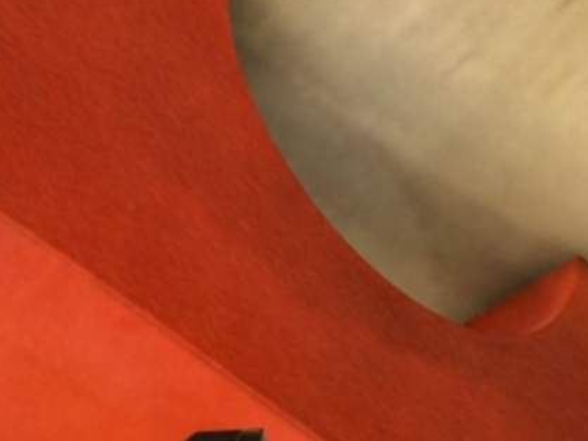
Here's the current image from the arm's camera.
Q: what is distance of the red arch block at (x=35, y=244) to the camera
Use centimetres.
A: Roughly 18.5 cm.
Q: Checking: how far is the red arch block at (x=35, y=244) from point (x=546, y=412) (centimetres)?
A: Roughly 9.1 cm.
Q: Along the viewing direction, how far away is point (x=536, y=336) (centimetres)?
A: Roughly 24.9 cm.
Q: Point (x=549, y=342) and point (x=500, y=205): distance (centimetres)?
A: Roughly 3.0 cm.
Q: Please tell me the depth of point (x=333, y=37) as seen from the camera. Use centimetres.
A: Roughly 25.2 cm.
Q: Would you say point (x=500, y=205) sits under 48 cm away from the camera?
A: Yes.
